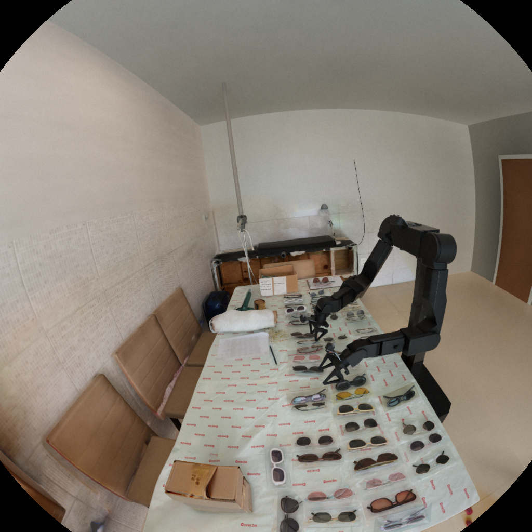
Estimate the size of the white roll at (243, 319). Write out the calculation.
Physical size ≈ 44.0 cm
Edges: (209, 322), (277, 318)
Apparent size = √((277 - 209)² + (322 - 318)²) = 68 px
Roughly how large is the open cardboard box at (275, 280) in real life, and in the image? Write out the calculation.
Physical size ≈ 30.2 cm
Edges: (259, 283), (297, 278)
Apparent size = √((297 - 259)² + (283 - 278)²) = 38 px
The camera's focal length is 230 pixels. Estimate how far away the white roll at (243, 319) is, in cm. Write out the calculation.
Depth = focal length · physical size / apparent size = 230 · 44.0 / 68 = 148.8 cm
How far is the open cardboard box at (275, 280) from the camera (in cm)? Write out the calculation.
Depth = focal length · physical size / apparent size = 230 · 30.2 / 38 = 182.8 cm
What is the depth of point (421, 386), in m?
1.174
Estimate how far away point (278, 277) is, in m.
1.780
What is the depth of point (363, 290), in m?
1.137
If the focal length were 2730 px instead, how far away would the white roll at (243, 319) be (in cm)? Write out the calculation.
Depth = focal length · physical size / apparent size = 2730 · 44.0 / 68 = 1766.5 cm
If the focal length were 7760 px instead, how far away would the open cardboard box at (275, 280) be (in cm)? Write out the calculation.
Depth = focal length · physical size / apparent size = 7760 · 30.2 / 38 = 6167.2 cm
